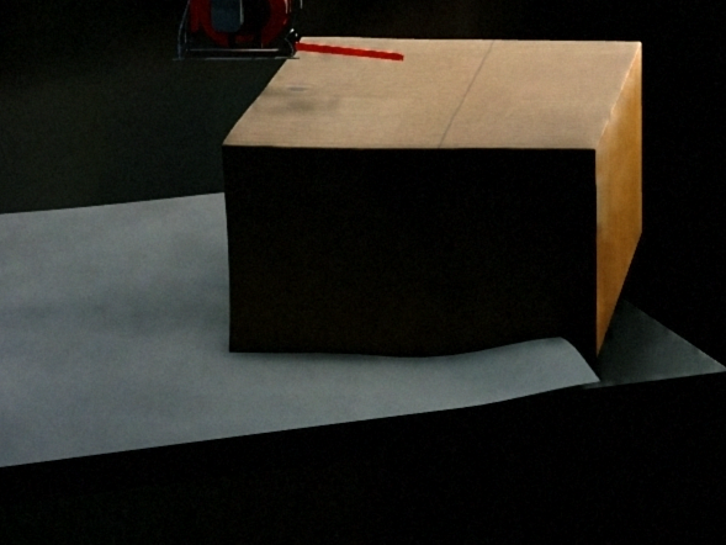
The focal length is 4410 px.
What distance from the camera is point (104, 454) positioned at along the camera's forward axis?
2.409 meters

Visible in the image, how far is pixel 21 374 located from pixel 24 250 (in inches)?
10.75

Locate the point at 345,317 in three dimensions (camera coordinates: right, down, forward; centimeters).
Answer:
(-1.0, 2.6, 256.1)

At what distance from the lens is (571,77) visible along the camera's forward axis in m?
2.689

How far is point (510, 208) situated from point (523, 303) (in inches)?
2.25

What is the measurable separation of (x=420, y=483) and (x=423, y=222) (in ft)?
1.546

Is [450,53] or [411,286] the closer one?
[411,286]

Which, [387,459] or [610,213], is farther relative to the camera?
[387,459]

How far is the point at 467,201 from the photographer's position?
253.0 centimetres

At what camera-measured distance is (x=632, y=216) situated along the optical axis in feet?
9.009

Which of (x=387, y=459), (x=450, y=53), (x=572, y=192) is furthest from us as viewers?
(x=387, y=459)

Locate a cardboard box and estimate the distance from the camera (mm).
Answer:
[443,206], 2534 mm

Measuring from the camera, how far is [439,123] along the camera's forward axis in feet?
8.469

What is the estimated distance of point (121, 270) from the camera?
9.052 ft

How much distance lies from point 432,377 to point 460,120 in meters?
0.166

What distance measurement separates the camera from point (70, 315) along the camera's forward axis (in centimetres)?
266.5

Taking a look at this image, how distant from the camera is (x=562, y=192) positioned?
2.520 metres

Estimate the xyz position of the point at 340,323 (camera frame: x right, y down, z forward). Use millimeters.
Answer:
(-13, 30, 2563)
